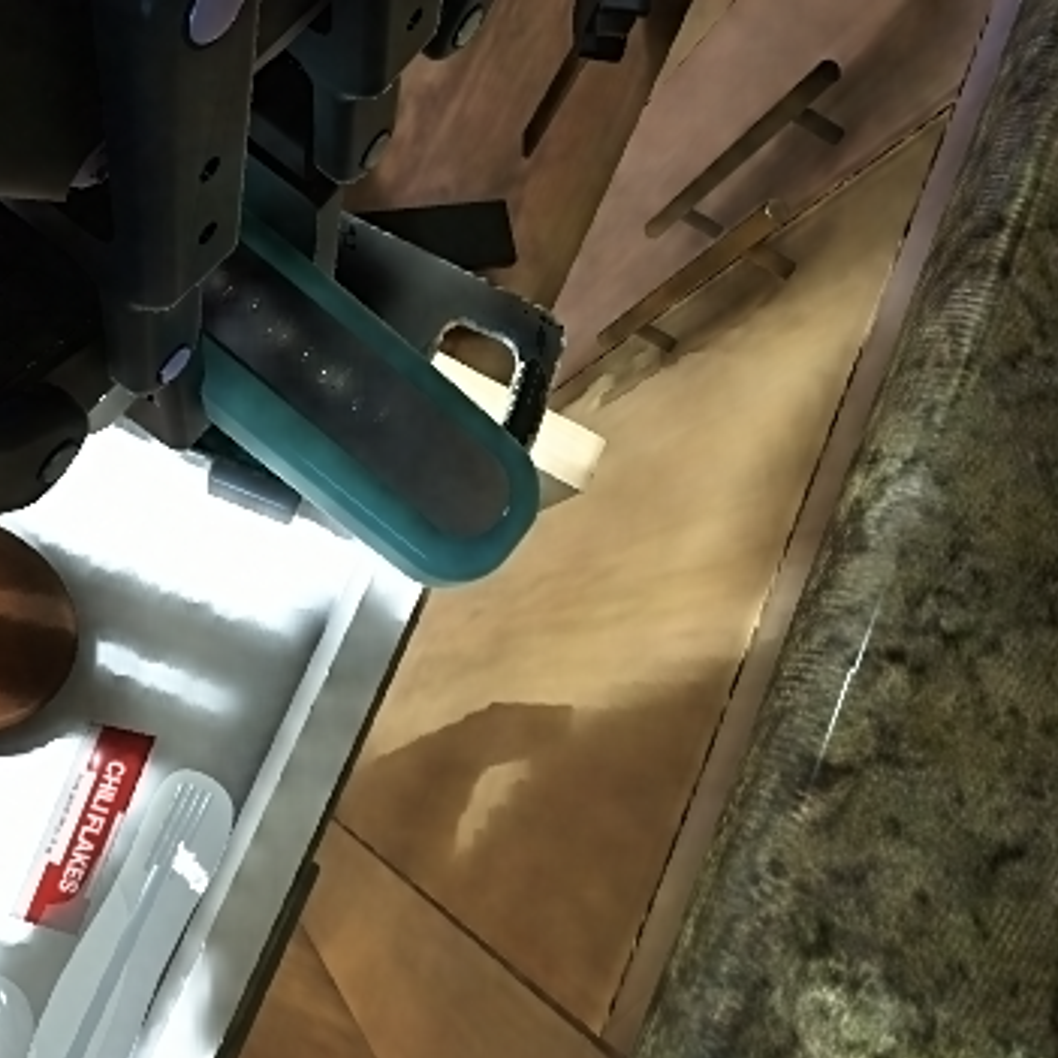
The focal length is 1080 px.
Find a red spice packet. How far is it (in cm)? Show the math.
Position in the image: (79, 812)
Opposite edges: (51, 903), (123, 729)
Span in pixels = √((123 - 51)² + (903 - 729)²) = 188 px
Physical span ≈ 5.9 cm
Depth = focal length × physical span / span in pixels = 1080 × 5.9 / 188 = 33.9 cm
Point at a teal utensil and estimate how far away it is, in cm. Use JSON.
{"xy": [381, 456], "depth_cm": 15.0}
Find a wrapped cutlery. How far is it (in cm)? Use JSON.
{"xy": [97, 1020], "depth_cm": 32.9}
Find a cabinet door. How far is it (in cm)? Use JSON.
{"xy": [598, 682], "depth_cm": 52.1}
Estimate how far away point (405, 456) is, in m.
0.151
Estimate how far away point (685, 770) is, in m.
0.401
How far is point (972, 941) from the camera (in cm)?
28.7
